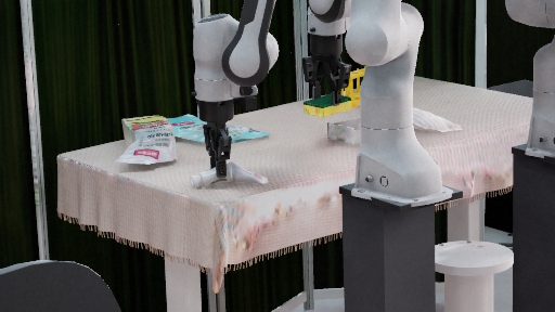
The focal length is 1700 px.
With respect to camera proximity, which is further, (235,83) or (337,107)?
(337,107)

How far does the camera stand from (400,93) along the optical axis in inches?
138.33

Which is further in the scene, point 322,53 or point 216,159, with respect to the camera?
point 322,53

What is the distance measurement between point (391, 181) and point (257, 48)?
39.0 centimetres

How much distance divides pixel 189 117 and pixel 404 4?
34.62 inches

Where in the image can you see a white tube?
(209,179)

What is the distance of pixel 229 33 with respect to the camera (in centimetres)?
358.7

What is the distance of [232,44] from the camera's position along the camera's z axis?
349.7cm

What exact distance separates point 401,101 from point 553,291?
2.207 feet

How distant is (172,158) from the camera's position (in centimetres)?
388.9

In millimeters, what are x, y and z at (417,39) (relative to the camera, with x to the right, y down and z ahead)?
(294, -244, 3554)

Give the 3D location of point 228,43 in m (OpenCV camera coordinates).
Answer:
(-0.104, -0.237, 3.590)

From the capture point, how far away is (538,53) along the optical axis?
382.2 centimetres

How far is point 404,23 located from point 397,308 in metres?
0.606

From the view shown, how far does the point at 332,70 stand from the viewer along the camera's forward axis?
12.993ft

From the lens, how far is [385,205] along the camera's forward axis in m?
3.490

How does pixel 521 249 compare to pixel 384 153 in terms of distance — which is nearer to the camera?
pixel 384 153

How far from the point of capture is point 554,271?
3.868 metres
